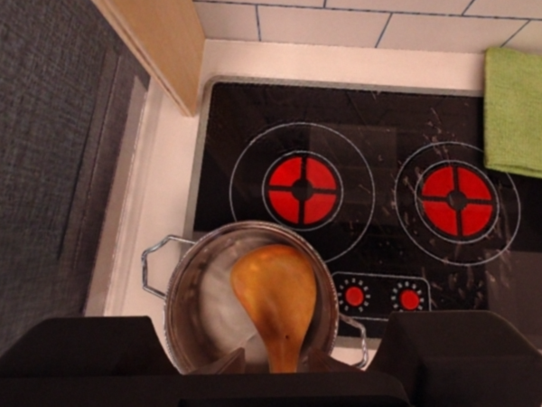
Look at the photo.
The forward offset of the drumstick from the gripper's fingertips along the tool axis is 0.8 in.
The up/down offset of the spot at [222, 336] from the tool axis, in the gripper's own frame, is 0.8 in down.
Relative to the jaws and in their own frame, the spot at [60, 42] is 7.2 in left, 6.7 in up and 6.2 in forward.
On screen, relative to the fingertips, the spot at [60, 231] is higher.
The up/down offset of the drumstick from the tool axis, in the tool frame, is 1.2 in up.
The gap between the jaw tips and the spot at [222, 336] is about 2.1 in.
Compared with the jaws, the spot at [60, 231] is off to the left.
